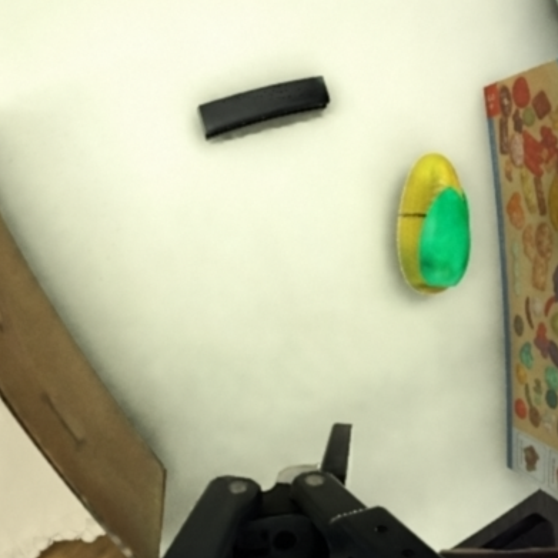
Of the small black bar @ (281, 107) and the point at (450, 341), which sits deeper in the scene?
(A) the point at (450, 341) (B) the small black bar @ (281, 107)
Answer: (A) the point at (450, 341)
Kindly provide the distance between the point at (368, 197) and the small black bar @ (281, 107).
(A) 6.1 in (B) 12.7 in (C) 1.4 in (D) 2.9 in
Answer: (D) 2.9 in
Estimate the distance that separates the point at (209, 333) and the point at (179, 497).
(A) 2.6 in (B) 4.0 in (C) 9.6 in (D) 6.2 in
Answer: (B) 4.0 in
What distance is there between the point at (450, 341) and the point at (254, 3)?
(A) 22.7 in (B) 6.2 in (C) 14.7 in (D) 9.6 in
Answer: (D) 9.6 in
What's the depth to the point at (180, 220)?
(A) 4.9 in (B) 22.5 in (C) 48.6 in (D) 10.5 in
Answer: (D) 10.5 in
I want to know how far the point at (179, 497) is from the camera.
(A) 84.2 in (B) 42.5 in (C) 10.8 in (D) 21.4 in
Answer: (C) 10.8 in
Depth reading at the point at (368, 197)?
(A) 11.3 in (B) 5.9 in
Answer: (A) 11.3 in
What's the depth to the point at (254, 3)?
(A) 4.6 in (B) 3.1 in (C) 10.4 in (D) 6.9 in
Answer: (C) 10.4 in
